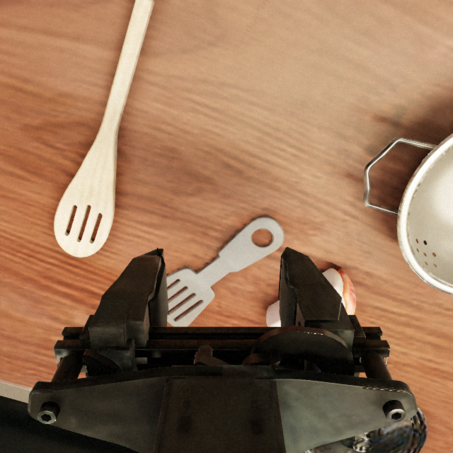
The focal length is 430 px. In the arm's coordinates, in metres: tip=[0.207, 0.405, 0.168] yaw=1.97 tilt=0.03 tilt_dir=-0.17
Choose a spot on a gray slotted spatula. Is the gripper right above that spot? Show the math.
Gray slotted spatula: pixel (244, 250)
Going straight down, the gripper lands at: (226, 198)
Error right in the picture ≈ 0.011 m
Error up in the picture ≈ -0.032 m
Picture right, in the arm's axes = (cos(yaw), sin(yaw)) = (cos(1.97), sin(1.97)) = (-0.389, 0.921)
Picture up, in the arm's axes = (-sin(yaw), cos(yaw)) = (-0.921, -0.389)
Move = error right × picture right + error up × picture up = 0.011 × (-0.389, 0.921) + (-0.032) × (-0.921, -0.389) = (0.025, 0.023) m
Goal = tip + move = (0.207, 0.405) + (0.025, 0.023) = (0.232, 0.428) m
Length of the move = √(0.025² + 0.023²) = 0.034 m
Lined up (within 0.02 m)? 0.034 ≥ 0.02, so no
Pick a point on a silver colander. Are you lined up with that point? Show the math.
Silver colander: pixel (429, 214)
Going straight down, the gripper lands at: (226, 198)
Error right in the picture ≈ 0.110 m
Error up in the picture ≈ -0.002 m
Picture right, in the arm's axes = (cos(yaw), sin(yaw)) = (cos(1.97), sin(1.97)) = (-0.389, 0.921)
Picture up, in the arm's axes = (-sin(yaw), cos(yaw)) = (-0.921, -0.389)
Move = error right × picture right + error up × picture up = 0.110 × (-0.389, 0.921) + (-0.002) × (-0.921, -0.389) = (-0.041, 0.102) m
Goal = tip + move = (0.207, 0.405) + (-0.041, 0.102) = (0.166, 0.507) m
Length of the move = √((-0.041)² + 0.102²) = 0.110 m
Lined up (within 0.02 m)? 0.110 ≥ 0.02, so no
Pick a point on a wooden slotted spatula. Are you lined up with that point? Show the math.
Wooden slotted spatula: pixel (101, 176)
Going straight down, the gripper lands at: (226, 198)
Error right in the picture ≈ -0.067 m
Error up in the picture ≈ 0.015 m
Picture right, in the arm's axes = (cos(yaw), sin(yaw)) = (cos(1.97), sin(1.97)) = (-0.389, 0.921)
Picture up, in the arm's axes = (-sin(yaw), cos(yaw)) = (-0.921, -0.389)
Move = error right × picture right + error up × picture up = -0.067 × (-0.389, 0.921) + 0.015 × (-0.921, -0.389) = (0.012, -0.068) m
Goal = tip + move = (0.207, 0.405) + (0.012, -0.068) = (0.219, 0.337) m
Length of the move = √(0.012² + (-0.068)²) = 0.069 m
Lined up (within 0.02 m)? 0.069 ≥ 0.02, so no
